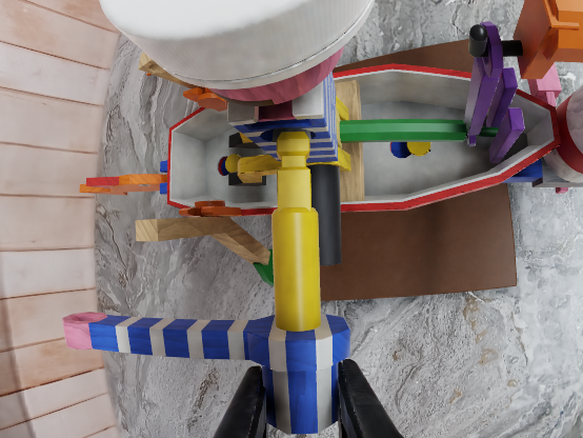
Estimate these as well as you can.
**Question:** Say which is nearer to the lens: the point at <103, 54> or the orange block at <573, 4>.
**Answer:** The orange block at <573, 4> is nearer.

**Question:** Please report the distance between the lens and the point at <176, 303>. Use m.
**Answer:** Depth: 0.354 m.

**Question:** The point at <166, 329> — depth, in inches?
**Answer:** I'd estimate 3.2 in.

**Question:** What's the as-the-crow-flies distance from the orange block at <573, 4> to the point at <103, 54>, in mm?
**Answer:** roughly 599 mm

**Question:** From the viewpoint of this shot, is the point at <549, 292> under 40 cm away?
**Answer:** yes

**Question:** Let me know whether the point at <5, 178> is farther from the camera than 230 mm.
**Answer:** yes

